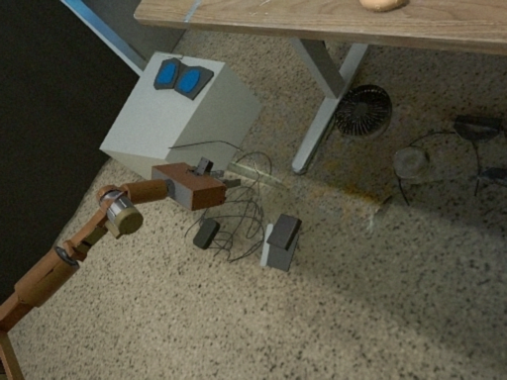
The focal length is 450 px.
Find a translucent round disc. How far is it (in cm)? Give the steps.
Pixel: (404, 165)
Endpoints: (391, 164), (430, 164)
Size in the image = 430 - 391 = 39 px
Physical size: about 12.0 cm
Depth = focal length * physical size / size in the image = 450 * 12.0 / 39 = 138.5 cm
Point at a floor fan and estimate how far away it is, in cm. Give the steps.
Pixel: (355, 122)
Endpoints: (335, 112), (391, 112)
Size in the image = 391 - 335 = 56 px
Physical size: about 20.5 cm
Depth = focal length * physical size / size in the image = 450 * 20.5 / 56 = 164.7 cm
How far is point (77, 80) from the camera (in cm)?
215.6
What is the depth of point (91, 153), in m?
2.31
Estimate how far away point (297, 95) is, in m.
1.90
